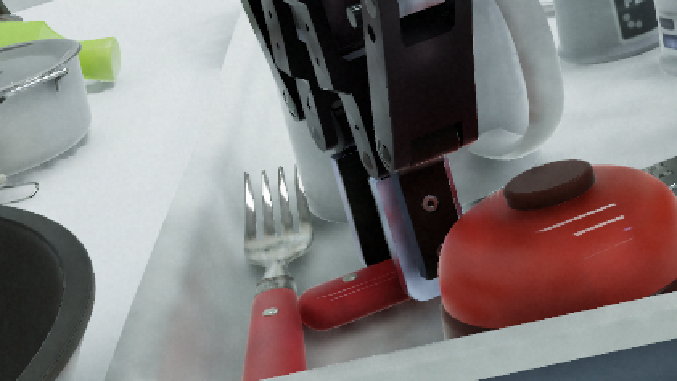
<question>How far off is the grey pot at (39, 135) from the red handled fork at (266, 344)?</question>
<answer>320 millimetres</answer>
<question>From pixel (34, 208), how far is pixel (652, 365)?</question>
<answer>364 millimetres</answer>
<question>Depth reading at pixel (60, 375)?</question>
<answer>383 millimetres</answer>
